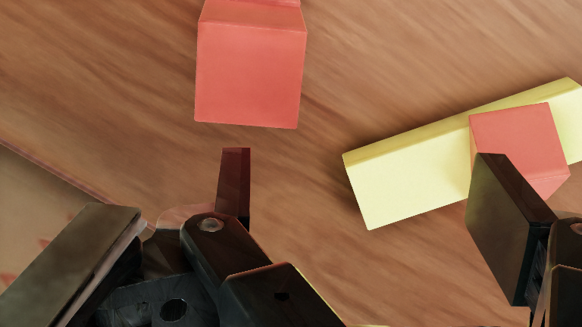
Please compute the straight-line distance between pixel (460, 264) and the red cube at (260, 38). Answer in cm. about 15 cm
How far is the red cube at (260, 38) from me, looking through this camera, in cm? about 18 cm
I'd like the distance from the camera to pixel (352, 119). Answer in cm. about 25 cm
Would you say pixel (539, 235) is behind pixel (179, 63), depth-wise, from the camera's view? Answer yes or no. no
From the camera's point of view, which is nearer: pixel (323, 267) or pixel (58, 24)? pixel (58, 24)
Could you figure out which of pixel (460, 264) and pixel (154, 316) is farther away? pixel (460, 264)
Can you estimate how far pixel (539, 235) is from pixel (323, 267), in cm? about 15 cm
